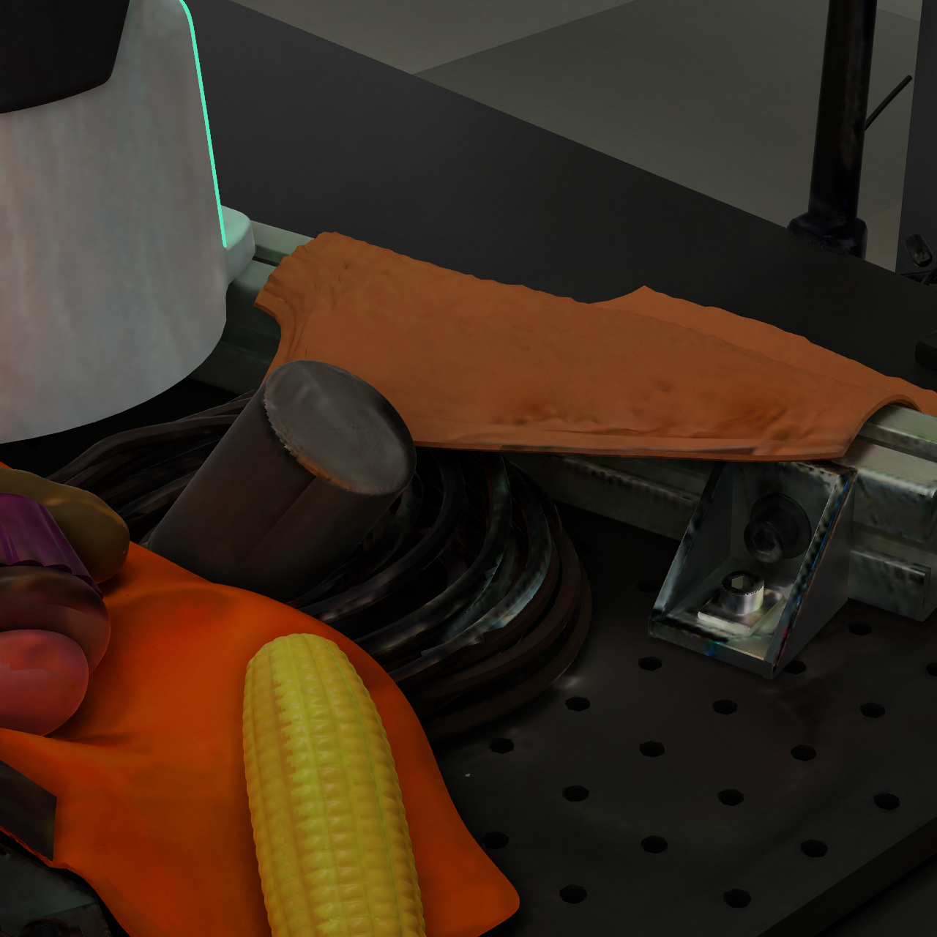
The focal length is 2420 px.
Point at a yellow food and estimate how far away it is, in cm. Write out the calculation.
Location: (344, 882)
Opposite edges: (248, 803), (398, 778)
Span in the image = √((398 − 248)² + (803 − 778)²) = 152 px
Real span ≈ 3.1 cm
Distance = focal length × real span / span in the image = 2420 × 3.1 / 152 = 49.4 cm
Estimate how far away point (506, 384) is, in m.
0.640
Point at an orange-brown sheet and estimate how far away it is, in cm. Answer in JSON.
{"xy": [772, 389], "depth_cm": 63.6}
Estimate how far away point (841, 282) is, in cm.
82.9
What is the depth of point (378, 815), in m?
0.492
